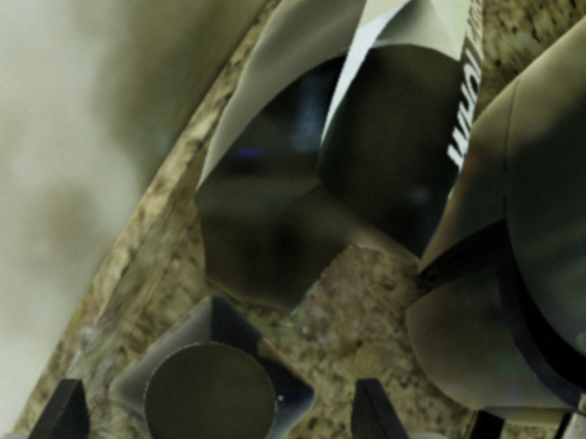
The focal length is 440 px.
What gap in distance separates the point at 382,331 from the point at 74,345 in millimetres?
284

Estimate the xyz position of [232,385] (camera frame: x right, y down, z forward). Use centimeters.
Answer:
(-1.3, 4.0, 9.8)

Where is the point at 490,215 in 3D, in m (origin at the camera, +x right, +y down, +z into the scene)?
(0.148, -0.002, 0.303)

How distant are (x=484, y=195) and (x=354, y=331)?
18.2cm

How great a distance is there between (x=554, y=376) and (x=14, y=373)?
1.157ft

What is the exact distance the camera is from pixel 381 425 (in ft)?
0.347

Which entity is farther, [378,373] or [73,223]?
[378,373]

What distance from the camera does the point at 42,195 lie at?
0.602ft

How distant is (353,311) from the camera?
422 mm

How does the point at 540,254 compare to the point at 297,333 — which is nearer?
the point at 540,254

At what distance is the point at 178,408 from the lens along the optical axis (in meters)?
0.094

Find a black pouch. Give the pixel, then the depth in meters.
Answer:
[333,173], 0.146 meters

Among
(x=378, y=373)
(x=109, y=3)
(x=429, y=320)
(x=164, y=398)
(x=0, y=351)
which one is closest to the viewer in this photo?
(x=164, y=398)

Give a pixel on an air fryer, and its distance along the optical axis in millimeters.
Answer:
[546, 316], 259 millimeters

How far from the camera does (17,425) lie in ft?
0.789

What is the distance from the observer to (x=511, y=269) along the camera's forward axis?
278mm

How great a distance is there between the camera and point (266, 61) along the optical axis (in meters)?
0.195

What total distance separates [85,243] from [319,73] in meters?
0.182

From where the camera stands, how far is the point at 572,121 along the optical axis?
0.774 feet
